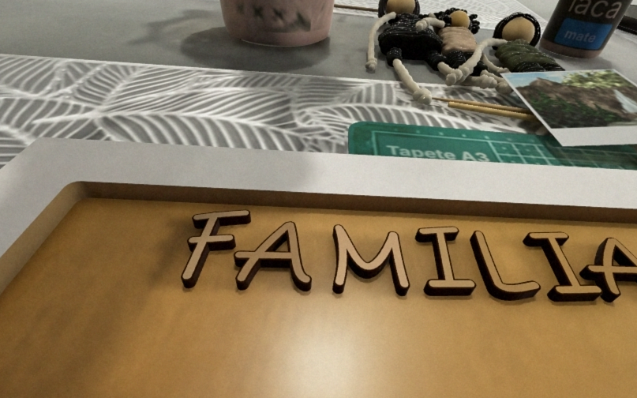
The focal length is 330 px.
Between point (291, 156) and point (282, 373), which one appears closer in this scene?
point (282, 373)

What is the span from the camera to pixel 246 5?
0.692ft

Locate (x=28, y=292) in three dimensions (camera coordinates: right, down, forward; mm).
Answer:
(-63, 21, 71)

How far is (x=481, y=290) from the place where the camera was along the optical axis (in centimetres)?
7.8

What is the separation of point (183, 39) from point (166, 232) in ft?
0.625

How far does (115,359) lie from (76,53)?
0.678 ft

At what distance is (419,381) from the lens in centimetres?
6.1

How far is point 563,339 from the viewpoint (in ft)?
0.228

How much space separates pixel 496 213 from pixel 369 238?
0.041 m

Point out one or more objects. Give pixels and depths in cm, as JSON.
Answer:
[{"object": "doll", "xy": [395, 5], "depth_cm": 26.8}, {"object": "bottle", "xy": [578, 9], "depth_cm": 23.6}, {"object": "wooden letter", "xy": [608, 273], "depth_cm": 8.0}]

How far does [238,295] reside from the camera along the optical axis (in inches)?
2.89

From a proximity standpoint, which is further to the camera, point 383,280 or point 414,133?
point 414,133

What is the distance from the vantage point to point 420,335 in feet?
0.225

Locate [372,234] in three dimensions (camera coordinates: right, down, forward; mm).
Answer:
(15, 10, 91)

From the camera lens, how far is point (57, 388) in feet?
0.187

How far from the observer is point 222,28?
254 millimetres

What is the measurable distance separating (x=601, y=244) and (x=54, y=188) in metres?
0.151
